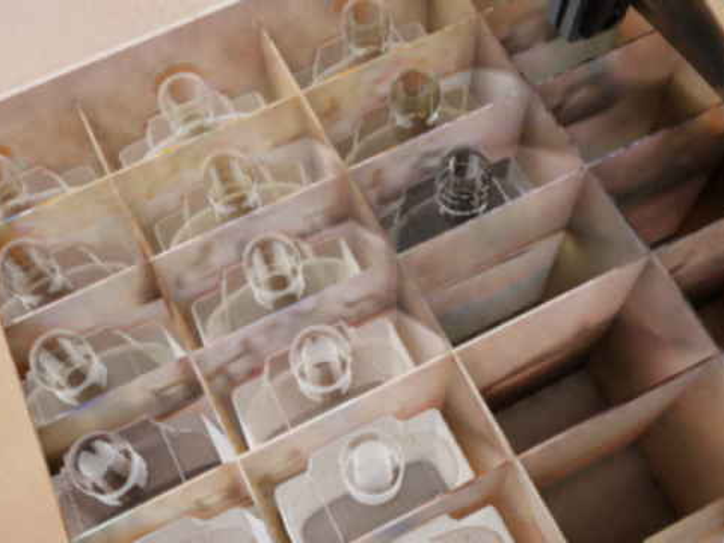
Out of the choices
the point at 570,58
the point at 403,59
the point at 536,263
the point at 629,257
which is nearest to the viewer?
the point at 629,257

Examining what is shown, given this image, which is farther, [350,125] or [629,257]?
[350,125]

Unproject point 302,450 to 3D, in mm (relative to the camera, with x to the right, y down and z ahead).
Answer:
(-29, 86, 437)

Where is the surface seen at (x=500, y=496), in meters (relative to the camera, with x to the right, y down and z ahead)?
(0.070, 0.114, 0.461)

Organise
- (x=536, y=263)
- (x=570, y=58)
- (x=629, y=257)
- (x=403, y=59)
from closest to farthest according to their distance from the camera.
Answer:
(x=629, y=257) < (x=403, y=59) < (x=536, y=263) < (x=570, y=58)

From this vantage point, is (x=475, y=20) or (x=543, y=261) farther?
(x=543, y=261)

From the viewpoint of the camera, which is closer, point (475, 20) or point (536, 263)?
point (475, 20)

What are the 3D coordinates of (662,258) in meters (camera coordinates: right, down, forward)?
(0.149, -0.006, 0.453)

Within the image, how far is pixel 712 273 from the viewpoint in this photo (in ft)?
1.756

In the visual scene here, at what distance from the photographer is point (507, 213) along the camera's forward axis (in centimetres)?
45.8

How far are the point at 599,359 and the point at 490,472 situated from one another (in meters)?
0.189

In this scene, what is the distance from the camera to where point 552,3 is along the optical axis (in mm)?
341

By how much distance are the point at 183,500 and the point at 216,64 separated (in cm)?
24.5

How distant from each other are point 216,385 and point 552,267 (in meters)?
0.223

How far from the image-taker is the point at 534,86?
47.9 centimetres

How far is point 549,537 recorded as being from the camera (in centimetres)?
40.0

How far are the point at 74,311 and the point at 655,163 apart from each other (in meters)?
0.316

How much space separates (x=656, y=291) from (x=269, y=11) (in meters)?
0.254

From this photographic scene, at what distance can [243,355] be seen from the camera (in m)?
0.451

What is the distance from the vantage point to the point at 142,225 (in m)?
0.516

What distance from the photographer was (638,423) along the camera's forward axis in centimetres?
49.4

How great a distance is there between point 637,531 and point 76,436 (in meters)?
0.332

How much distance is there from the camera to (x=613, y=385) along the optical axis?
1.826 feet
